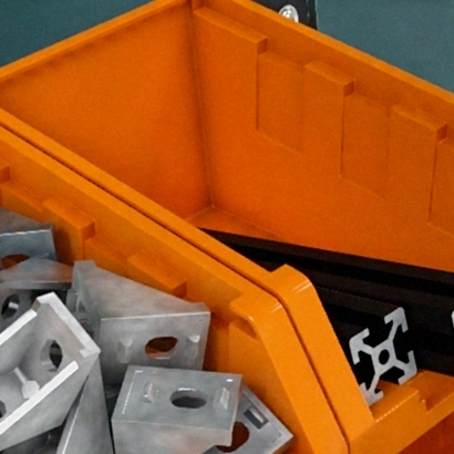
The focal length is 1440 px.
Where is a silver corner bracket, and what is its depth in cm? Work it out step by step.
Pixel: (146, 423)
Endpoints: (111, 418), (232, 429)
Size in the image = √((232 - 111)² + (429 - 418)²) = 121 px
Actual size ≈ 2.9 cm
Depth = focal length × actual size / size in the image = 1440 × 2.9 / 121 = 34.5 cm
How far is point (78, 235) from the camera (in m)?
0.393
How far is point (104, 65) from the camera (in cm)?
47.3
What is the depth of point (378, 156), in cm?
45.4
